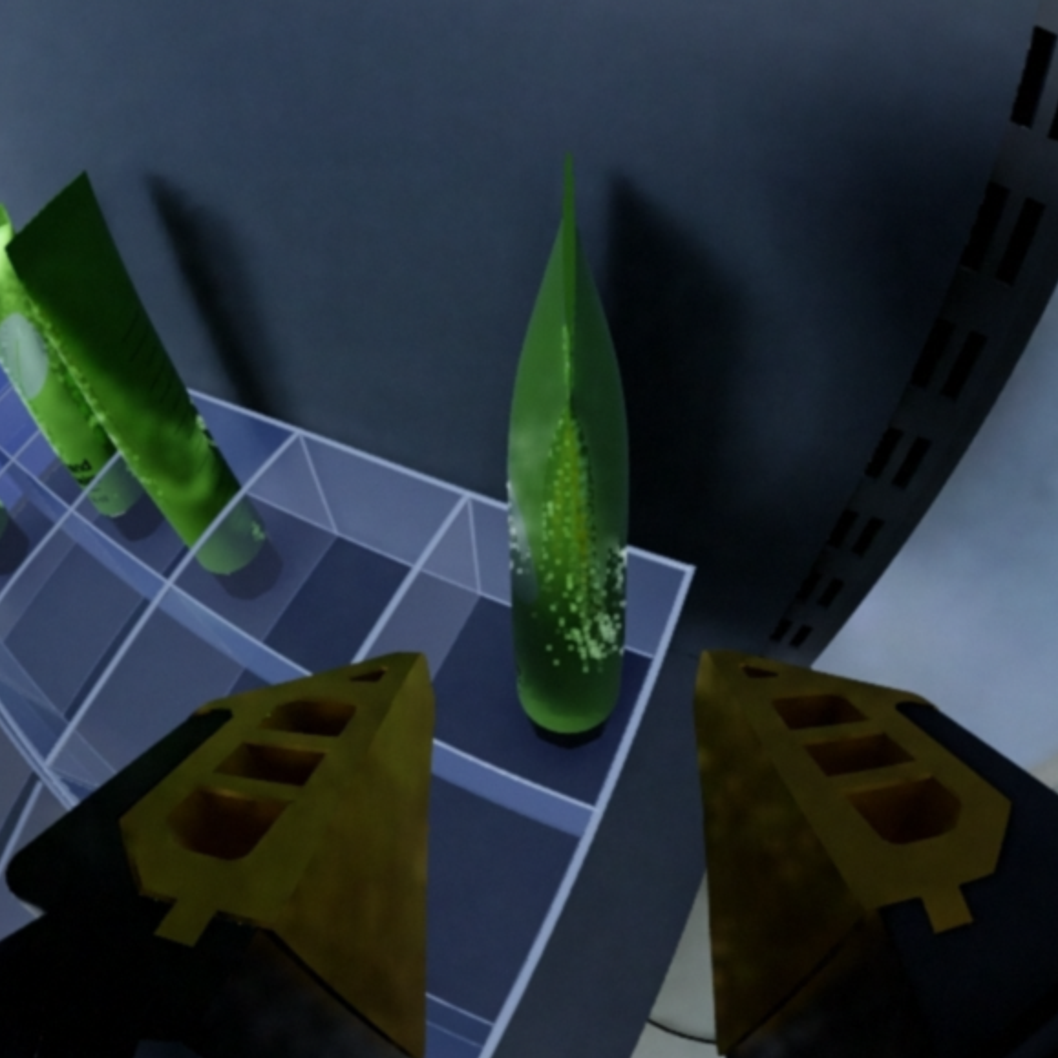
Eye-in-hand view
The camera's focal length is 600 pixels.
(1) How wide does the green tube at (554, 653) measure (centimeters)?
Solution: 1.6 centimetres
